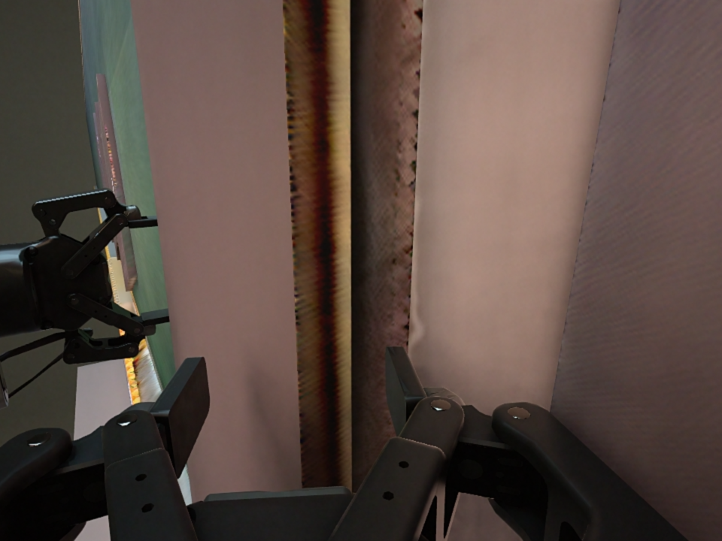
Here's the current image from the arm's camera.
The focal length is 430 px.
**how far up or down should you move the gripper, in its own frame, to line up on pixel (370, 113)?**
up by 94 millimeters

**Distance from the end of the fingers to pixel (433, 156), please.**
96 millimeters

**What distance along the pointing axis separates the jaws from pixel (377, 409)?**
34 millimeters

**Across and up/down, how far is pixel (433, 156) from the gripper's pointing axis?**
right by 52 millimeters, up by 78 millimeters

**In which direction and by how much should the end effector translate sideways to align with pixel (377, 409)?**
right by 36 millimeters

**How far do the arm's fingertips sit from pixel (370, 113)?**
102 millimeters

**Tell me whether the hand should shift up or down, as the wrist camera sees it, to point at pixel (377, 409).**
down

